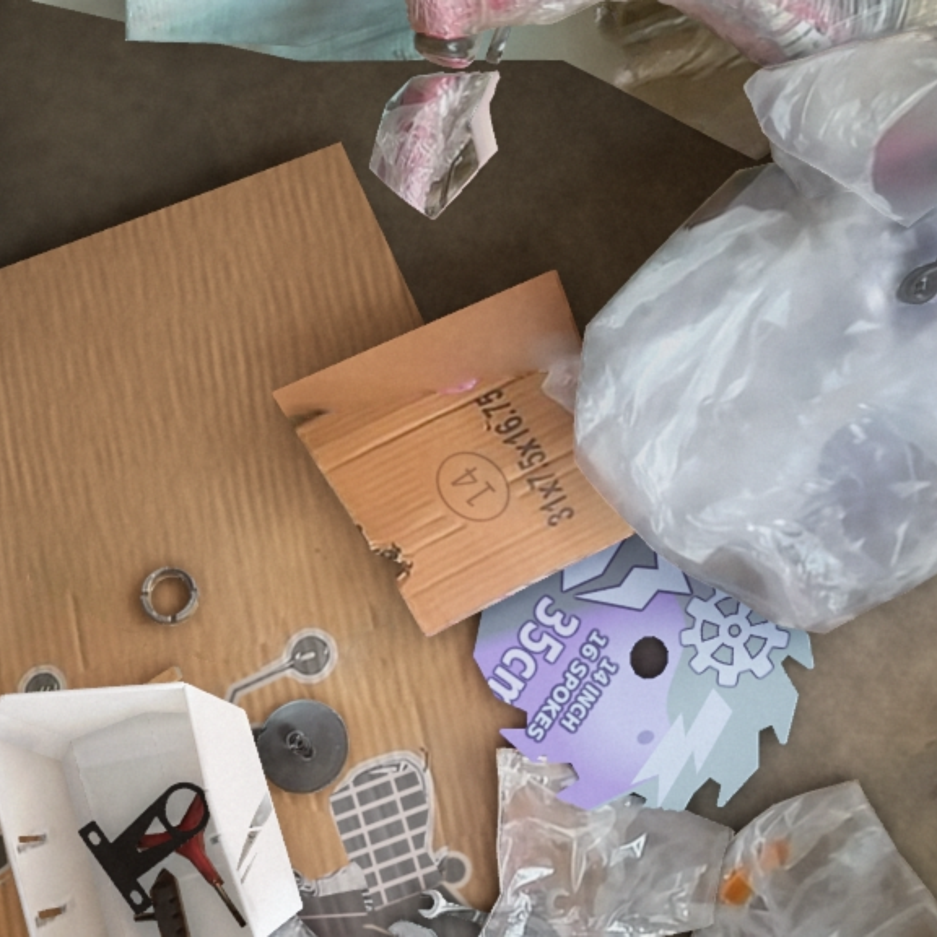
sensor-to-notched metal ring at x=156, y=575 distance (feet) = 4.5
